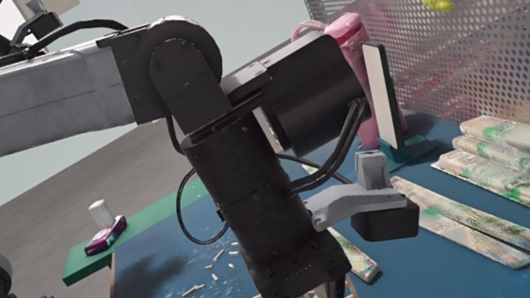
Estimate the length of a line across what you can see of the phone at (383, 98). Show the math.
Physical size: about 15.3 cm
Opposite edges: (372, 41), (393, 148)
Size in the image = sqrt((393 - 372)^2 + (148 - 41)^2) = 109 px
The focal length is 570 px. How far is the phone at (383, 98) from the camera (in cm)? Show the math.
Depth = focal length * physical size / size in the image = 570 * 15.3 / 109 = 80.0 cm
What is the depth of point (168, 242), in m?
1.023
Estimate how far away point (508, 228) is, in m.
0.569
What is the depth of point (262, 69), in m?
0.379
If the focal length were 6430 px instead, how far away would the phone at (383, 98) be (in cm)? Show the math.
Depth = focal length * physical size / size in the image = 6430 * 15.3 / 109 = 902.6 cm
